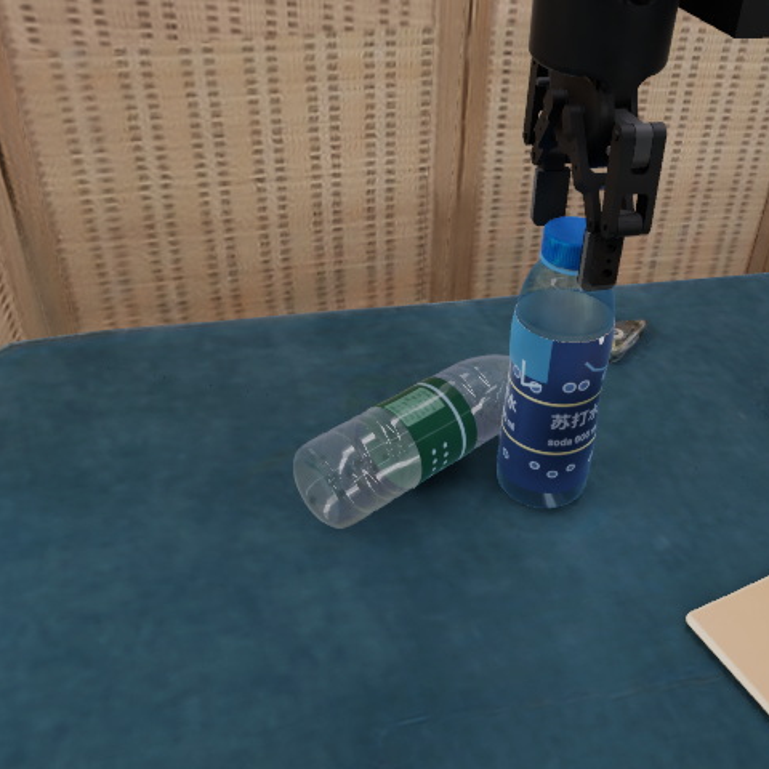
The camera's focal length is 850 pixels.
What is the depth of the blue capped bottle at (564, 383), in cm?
56.7
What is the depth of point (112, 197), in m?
1.00
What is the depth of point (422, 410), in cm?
60.4
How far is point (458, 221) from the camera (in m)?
1.09
